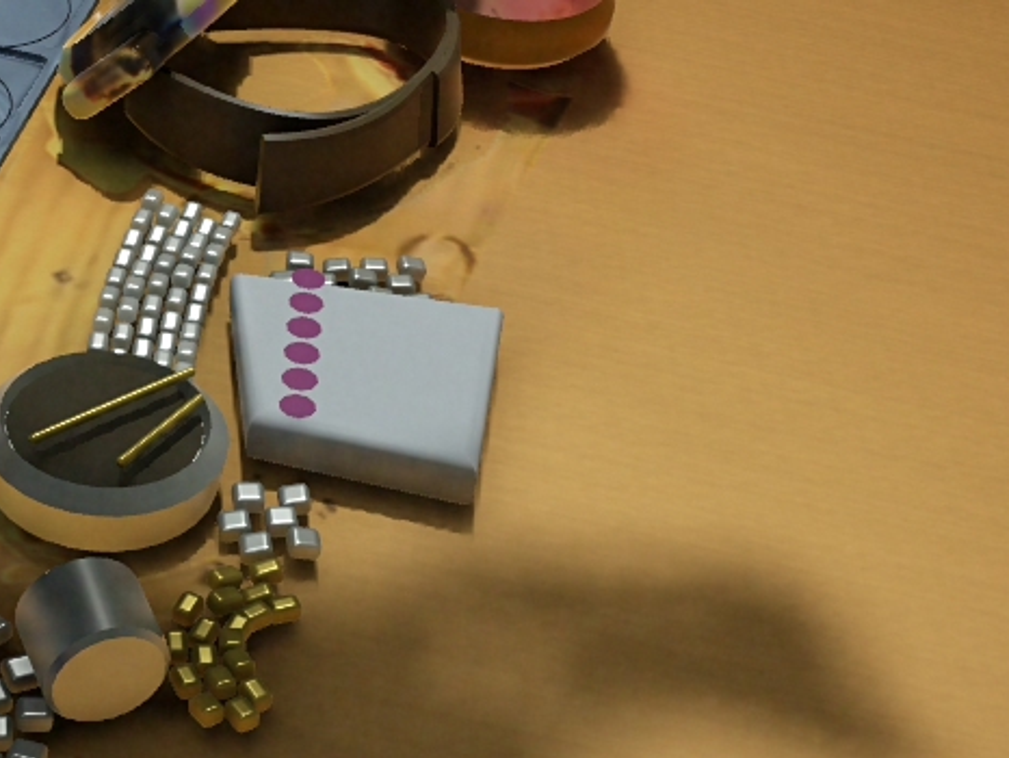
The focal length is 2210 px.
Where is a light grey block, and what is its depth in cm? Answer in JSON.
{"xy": [334, 384], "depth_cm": 35.1}
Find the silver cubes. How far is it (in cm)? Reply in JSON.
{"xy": [241, 525], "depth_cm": 33.3}
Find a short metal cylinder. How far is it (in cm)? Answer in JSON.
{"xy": [68, 616], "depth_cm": 29.5}
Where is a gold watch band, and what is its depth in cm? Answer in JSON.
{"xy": [234, 633], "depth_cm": 31.4}
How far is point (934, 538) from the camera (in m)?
0.361
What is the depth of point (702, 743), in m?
0.319
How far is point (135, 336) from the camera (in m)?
0.363
